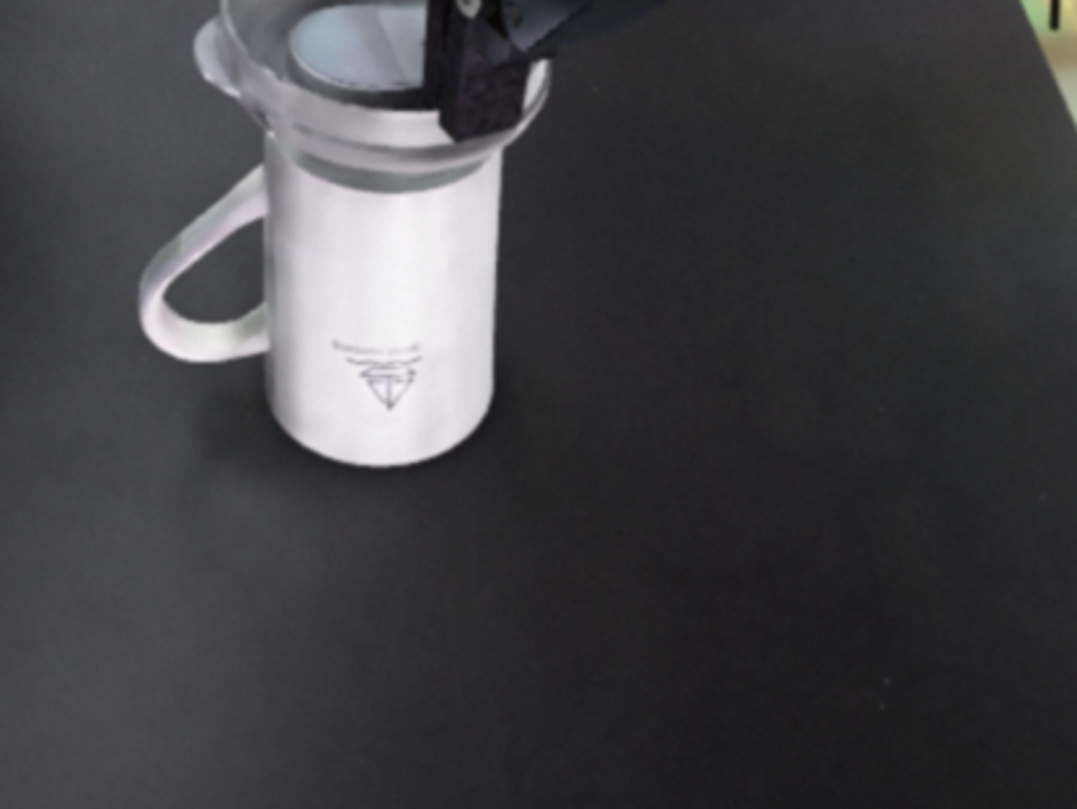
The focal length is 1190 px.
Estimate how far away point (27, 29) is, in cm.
54.9
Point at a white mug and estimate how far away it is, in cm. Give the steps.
Position in the image: (344, 355)
Endpoints: (139, 286), (492, 310)
Span in the image = sqrt((492 - 139)^2 + (310 - 286)^2) = 354 px
Real span ≈ 11.4 cm
Distance from the camera = focal length * real span / span in the image = 1190 * 11.4 / 354 = 38.3 cm
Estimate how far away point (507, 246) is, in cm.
51.9
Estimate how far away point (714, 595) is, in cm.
42.5
